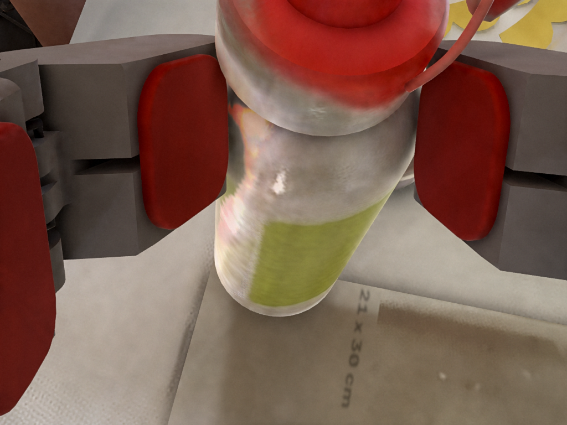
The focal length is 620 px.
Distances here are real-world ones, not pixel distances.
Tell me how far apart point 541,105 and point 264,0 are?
0.158 feet

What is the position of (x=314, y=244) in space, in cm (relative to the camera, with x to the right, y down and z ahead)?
(0.8, 0.8, 16.3)

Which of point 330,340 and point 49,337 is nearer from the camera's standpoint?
point 49,337

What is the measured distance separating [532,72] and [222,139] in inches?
2.47

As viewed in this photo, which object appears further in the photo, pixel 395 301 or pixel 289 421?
pixel 395 301

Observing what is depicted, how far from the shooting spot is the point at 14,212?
70 millimetres

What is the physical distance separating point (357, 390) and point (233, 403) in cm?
4.9

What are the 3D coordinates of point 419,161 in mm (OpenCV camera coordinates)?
(29, -11, 131)

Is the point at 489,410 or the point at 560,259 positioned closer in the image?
the point at 560,259

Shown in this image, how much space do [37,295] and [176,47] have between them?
0.198 feet

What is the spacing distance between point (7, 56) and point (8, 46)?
91.1cm

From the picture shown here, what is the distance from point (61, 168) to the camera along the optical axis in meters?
0.103

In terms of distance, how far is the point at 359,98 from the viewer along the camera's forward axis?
0.356 feet

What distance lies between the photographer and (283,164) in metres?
0.132

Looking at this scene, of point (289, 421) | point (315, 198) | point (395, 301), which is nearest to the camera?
point (315, 198)

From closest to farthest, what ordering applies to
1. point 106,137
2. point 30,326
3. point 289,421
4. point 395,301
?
1. point 30,326
2. point 106,137
3. point 289,421
4. point 395,301

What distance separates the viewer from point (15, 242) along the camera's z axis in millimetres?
70

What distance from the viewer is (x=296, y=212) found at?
0.475 ft

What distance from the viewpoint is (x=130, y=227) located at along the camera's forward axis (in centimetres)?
11.0

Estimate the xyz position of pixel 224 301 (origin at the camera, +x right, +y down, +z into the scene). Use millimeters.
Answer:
(-25, 38, 265)

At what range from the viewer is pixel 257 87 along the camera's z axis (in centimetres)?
11.3

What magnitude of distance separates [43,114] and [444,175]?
2.88 inches

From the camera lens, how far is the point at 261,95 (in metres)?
0.115
